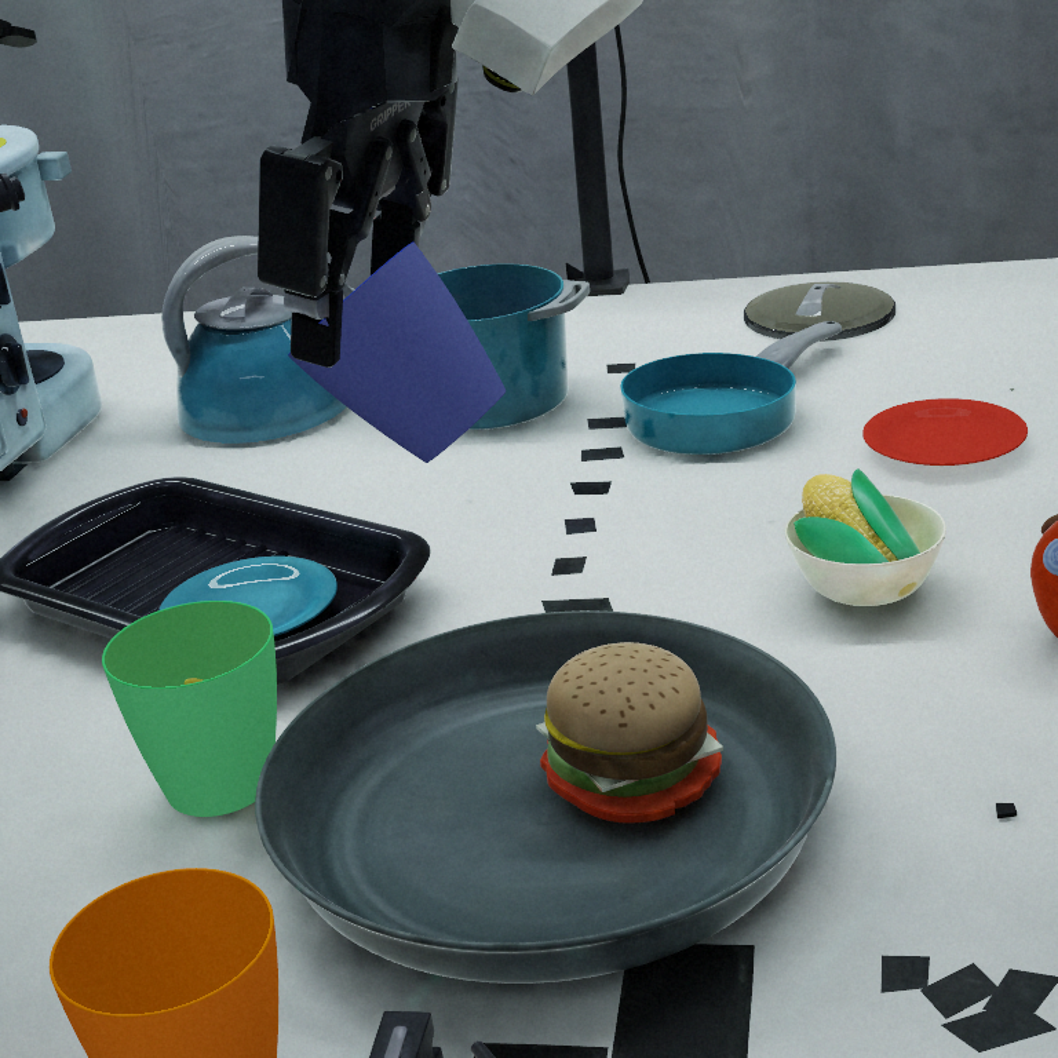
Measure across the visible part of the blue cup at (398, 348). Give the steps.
Physical size ≈ 8.0 cm
Endpoints: (348, 296), (473, 424)
Size in the image = √((473 − 348)² + (424 − 296)²) = 179 px
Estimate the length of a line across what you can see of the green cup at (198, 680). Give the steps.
Physical size ≈ 10.1 cm
Endpoints: (174, 606), (241, 808)
Size in the image = √((241 − 174)² + (808 − 606)²) = 213 px
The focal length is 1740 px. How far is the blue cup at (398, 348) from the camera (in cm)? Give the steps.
Depth = focal length × physical size ÷ size in the image = 1740 × 8.0 ÷ 179 = 77.8 cm
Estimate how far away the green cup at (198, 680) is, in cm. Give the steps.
Depth = focal length × physical size ÷ size in the image = 1740 × 10.1 ÷ 213 = 82.5 cm
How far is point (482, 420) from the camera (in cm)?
116.8
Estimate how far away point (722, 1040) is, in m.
0.640
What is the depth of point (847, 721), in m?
0.817
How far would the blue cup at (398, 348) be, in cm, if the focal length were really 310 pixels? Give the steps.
Depth = focal length × physical size ÷ size in the image = 310 × 8.0 ÷ 179 = 13.9 cm
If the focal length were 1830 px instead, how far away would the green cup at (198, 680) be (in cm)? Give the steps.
Depth = focal length × physical size ÷ size in the image = 1830 × 10.1 ÷ 213 = 86.8 cm
